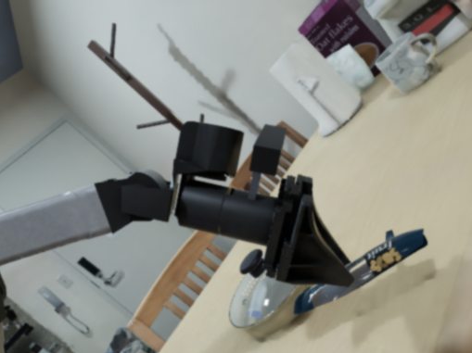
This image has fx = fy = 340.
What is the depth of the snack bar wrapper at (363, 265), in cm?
38.5
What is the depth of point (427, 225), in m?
0.419
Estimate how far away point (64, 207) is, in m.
0.358
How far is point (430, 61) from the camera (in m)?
0.749
